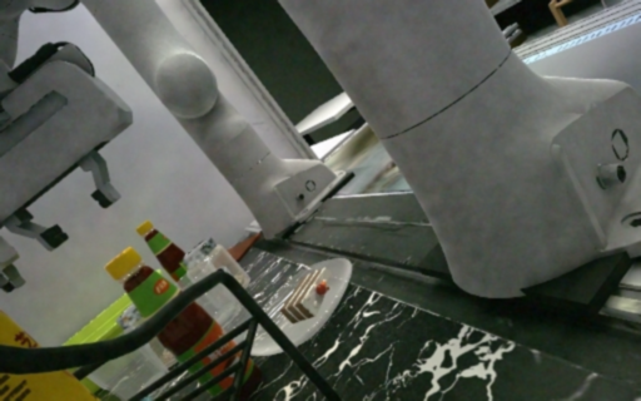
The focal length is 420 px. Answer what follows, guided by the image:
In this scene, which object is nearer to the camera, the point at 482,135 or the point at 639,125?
the point at 482,135

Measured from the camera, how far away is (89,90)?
360 mm

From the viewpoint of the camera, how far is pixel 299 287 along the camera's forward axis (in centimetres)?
51.4

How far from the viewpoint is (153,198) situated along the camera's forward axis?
1125 mm

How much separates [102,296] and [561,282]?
1087 mm

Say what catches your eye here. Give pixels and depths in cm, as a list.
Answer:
- black wire dish rack [84,360]: 10.8 cm

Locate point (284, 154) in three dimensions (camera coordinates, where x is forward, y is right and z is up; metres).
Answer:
(1.269, -0.107, 0.137)

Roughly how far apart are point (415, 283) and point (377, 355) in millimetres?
99

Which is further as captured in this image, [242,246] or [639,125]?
[242,246]

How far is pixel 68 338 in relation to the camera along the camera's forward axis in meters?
1.043

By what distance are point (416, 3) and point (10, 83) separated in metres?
0.338

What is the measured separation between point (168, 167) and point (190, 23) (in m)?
0.406

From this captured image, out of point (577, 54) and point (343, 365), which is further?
point (577, 54)

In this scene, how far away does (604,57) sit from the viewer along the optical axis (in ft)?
1.819

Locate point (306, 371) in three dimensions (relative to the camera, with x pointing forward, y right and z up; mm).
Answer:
(213, -7, -86)

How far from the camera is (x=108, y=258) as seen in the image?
108.0 centimetres

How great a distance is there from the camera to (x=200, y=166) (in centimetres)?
117.4

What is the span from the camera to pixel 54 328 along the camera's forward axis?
103.2cm
